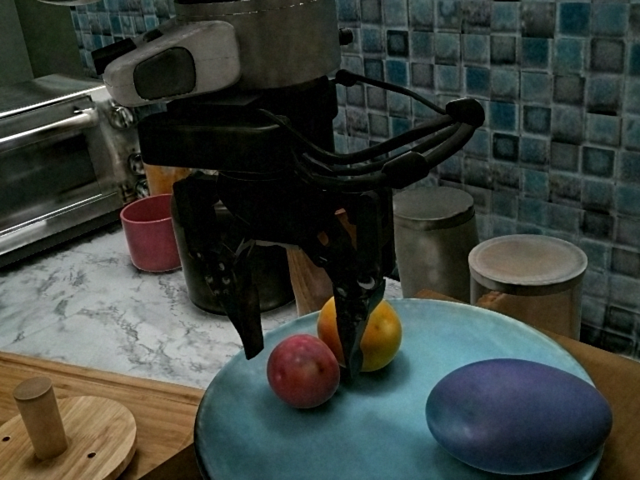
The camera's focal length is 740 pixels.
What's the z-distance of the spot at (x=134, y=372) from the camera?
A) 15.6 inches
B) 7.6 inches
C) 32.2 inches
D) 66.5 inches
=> C
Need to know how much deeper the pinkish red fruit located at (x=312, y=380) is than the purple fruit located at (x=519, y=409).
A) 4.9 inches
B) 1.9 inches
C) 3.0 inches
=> C
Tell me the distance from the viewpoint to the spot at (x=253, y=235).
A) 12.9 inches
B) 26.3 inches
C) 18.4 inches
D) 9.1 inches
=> C
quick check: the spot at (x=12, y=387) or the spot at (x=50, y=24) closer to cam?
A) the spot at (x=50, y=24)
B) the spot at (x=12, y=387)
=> B
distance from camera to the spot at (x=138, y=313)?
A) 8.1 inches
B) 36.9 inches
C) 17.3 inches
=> B
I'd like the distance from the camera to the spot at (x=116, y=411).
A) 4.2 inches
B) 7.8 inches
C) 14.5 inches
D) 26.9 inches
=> D
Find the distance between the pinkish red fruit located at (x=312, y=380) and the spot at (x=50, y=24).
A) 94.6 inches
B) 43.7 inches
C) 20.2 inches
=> B
